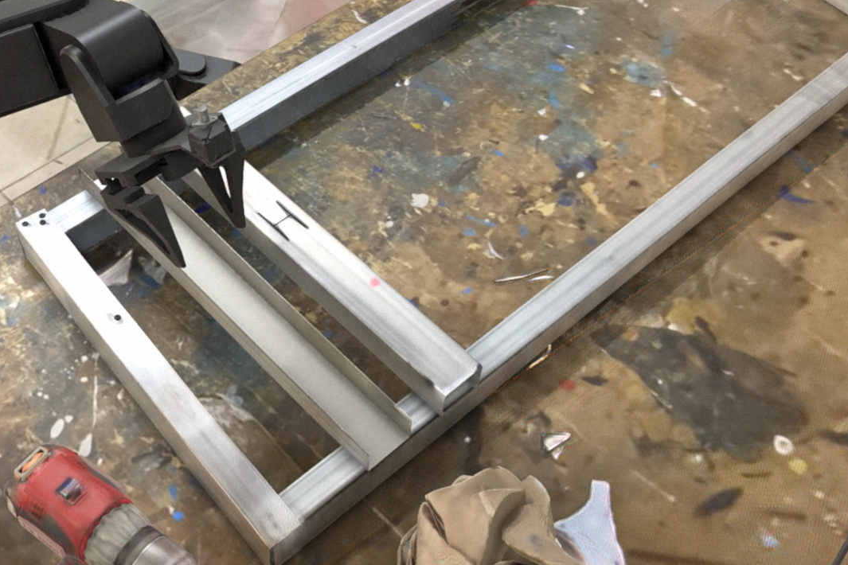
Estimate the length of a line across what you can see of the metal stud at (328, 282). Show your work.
True size ≈ 6.0 cm
Edges: (313, 299), (354, 254)
Size in pixels = √((354 - 313)² + (299 - 254)²) = 61 px
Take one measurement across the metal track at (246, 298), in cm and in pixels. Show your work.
True size ≈ 6.1 cm
Edges: (221, 325), (264, 280)
Size in pixels = √((264 - 221)² + (325 - 280)²) = 62 px
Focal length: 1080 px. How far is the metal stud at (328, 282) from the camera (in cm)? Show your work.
Depth = focal length · true size / size in pixels = 1080 · 6.0 / 61 = 106.2 cm
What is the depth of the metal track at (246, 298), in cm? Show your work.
Depth = focal length · true size / size in pixels = 1080 · 6.1 / 62 = 106.3 cm
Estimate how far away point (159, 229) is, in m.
0.874
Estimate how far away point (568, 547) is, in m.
0.994
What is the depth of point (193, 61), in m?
1.681
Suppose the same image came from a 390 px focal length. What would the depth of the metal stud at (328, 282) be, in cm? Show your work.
Depth = focal length · true size / size in pixels = 390 · 6.0 / 61 = 38.4 cm
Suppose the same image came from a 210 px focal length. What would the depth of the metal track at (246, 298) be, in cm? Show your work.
Depth = focal length · true size / size in pixels = 210 · 6.1 / 62 = 20.7 cm
